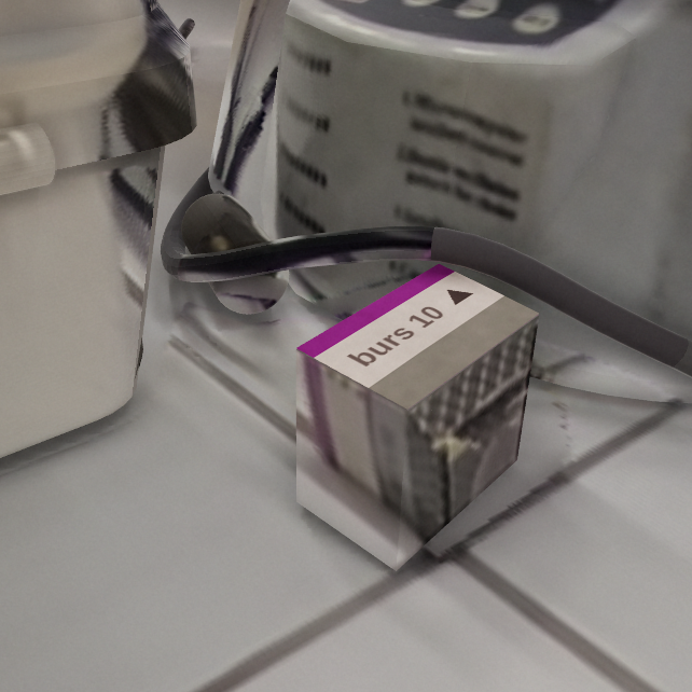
(1) i need the depth for the spot at [293, 2]
(in centimetres)
Solution: 22.8
(2) Which object lies further away from the lens, the spot at [381, 56] or the spot at [386, 484]?
Solution: spot at [381, 56]
(3) What's the distance to the spot at [308, 243] from the camera position (centimetres)?
Solution: 18.9
(4) What's the z-distance of the spot at [3, 236] from the camera (centimetres)?
Solution: 15.3
(5) So how far away from us is the spot at [218, 225] in this picture (centimetres)?
Solution: 23.7
(6) Give me the range from the camera to the spot at [307, 426]. (in centimetres)
Solution: 16.3
(7) How much is the distance from the spot at [293, 2] to the spot at [381, 56] (centimetres)?
Solution: 4.7
(8) Find the distance between the spot at [3, 236] and the spot at [386, 484]. (in centimetres)
Solution: 7.6
